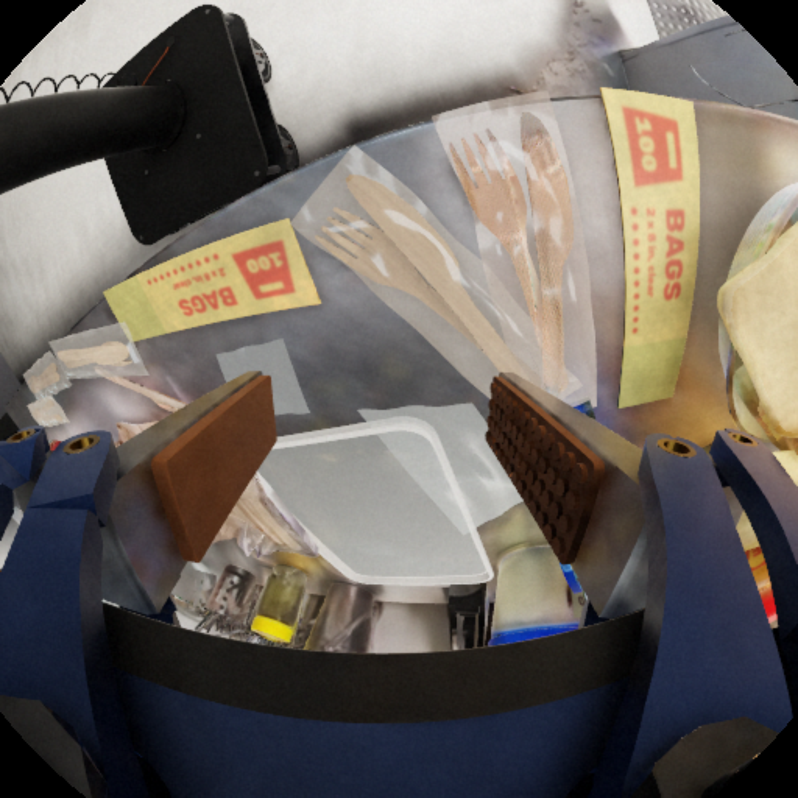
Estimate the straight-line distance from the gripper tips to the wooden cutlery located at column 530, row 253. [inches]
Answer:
4.3 inches
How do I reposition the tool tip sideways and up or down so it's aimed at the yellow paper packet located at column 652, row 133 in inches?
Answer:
5.0 inches to the right, 4.8 inches up
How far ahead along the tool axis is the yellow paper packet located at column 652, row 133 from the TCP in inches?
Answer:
1.2 inches
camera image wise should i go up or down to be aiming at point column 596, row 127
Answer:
Up
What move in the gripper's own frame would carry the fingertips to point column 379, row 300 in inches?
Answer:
0.1 inches to the left, 1.1 inches up, 3.9 inches forward
